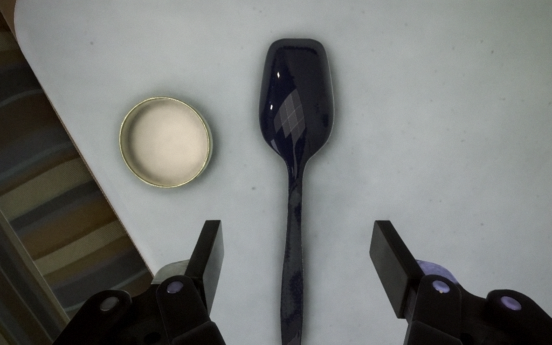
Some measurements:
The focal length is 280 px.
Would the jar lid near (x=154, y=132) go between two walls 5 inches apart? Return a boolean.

true

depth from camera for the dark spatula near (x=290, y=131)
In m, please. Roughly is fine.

0.18 metres

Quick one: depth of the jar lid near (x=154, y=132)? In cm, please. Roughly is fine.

21 centimetres

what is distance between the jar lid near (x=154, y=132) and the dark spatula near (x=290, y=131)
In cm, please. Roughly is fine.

10 centimetres

